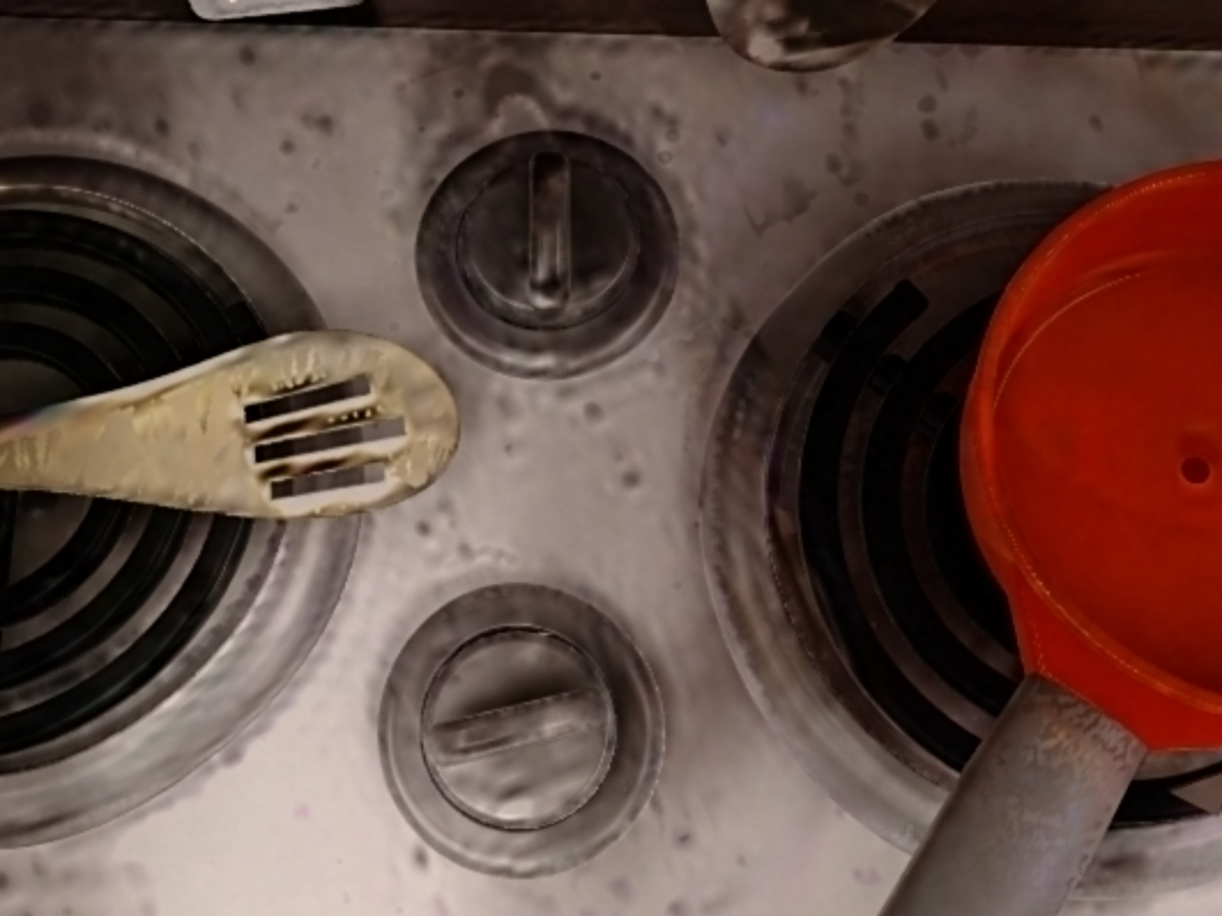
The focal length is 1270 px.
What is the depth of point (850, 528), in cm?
23.9
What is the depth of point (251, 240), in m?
0.26
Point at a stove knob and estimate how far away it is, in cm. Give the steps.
Pixel: (535, 712)
Endpoints: (450, 660), (587, 798)
Span in pixels = √((587 - 450)² + (798 - 660)²) = 194 px
Actual span ≈ 3.5 cm
Distance from the camera = focal length · actual span / span in pixels = 1270 · 3.5 / 194 = 22.9 cm
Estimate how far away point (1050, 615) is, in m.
0.19
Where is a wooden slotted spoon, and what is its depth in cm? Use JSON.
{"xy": [157, 443], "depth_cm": 23.2}
